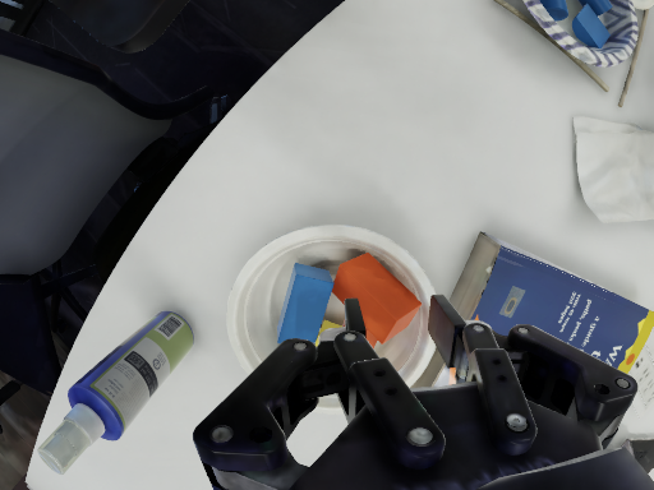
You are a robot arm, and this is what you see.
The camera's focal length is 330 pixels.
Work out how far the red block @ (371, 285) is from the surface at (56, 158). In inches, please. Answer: ~16.3 in
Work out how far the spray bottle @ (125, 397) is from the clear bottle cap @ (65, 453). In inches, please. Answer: ~2.5 in
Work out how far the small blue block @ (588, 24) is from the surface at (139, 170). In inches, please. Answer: ~26.7 in
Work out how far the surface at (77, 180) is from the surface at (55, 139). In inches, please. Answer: ~5.5 in
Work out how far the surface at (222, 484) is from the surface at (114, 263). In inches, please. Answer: ~26.0 in
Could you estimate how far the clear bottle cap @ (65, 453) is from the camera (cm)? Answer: ~12.9 cm
